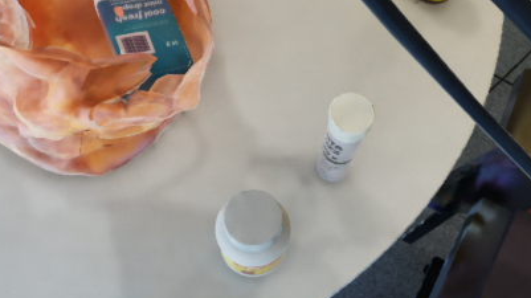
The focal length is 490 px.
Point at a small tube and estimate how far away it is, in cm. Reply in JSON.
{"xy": [340, 152], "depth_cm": 37.6}
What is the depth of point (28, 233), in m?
0.40
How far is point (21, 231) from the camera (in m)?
0.40
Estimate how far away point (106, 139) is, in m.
0.39
